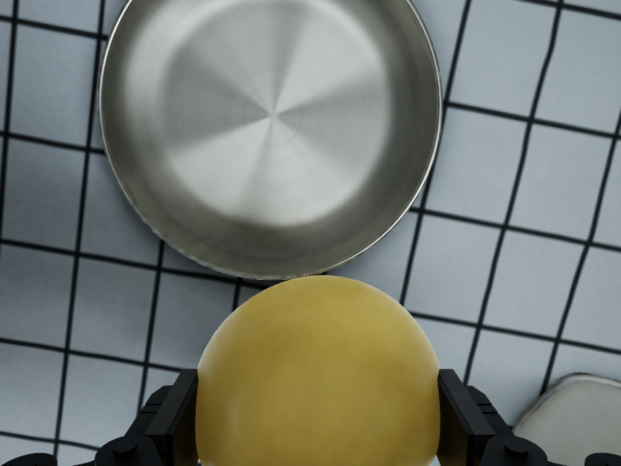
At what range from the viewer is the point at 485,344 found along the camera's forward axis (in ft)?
0.701

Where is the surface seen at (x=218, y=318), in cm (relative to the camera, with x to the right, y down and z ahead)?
(-4.2, 3.9, 21.3)

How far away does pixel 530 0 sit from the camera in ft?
0.623

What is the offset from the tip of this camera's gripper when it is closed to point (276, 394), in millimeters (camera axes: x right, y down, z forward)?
(-10, -15, -41)

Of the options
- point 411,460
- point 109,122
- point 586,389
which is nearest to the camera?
point 411,460

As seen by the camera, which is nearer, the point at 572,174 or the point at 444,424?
the point at 444,424

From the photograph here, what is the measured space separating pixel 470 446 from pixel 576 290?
13.3cm

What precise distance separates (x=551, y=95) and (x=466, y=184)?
0.165ft

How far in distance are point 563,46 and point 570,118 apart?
0.097ft

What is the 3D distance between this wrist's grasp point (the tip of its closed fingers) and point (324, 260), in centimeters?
6.4

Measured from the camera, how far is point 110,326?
0.215 meters

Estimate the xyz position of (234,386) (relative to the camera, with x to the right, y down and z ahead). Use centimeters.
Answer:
(-1.9, 3.8, 11.5)

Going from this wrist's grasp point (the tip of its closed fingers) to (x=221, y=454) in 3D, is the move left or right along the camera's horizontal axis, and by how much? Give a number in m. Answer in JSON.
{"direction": "left", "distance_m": 0.022}

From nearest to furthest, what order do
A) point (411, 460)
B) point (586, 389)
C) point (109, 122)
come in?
point (411, 460)
point (109, 122)
point (586, 389)

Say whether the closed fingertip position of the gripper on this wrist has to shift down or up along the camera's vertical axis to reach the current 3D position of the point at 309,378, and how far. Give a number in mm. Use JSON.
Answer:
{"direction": "up", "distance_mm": 18}

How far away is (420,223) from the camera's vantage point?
0.205m

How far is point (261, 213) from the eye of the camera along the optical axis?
8.00 inches

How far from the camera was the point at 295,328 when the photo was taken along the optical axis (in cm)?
11.9

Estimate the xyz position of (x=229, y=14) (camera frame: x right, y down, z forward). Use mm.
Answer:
(-33, -89, 190)

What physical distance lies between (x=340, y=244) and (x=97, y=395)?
0.137 meters

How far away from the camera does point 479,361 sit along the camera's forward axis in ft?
0.706

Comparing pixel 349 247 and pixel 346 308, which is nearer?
pixel 346 308

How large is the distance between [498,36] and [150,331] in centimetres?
19.9

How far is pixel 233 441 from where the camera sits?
100 mm

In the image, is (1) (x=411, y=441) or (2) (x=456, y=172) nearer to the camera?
(1) (x=411, y=441)

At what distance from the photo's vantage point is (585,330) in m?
0.212

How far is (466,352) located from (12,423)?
21.9cm
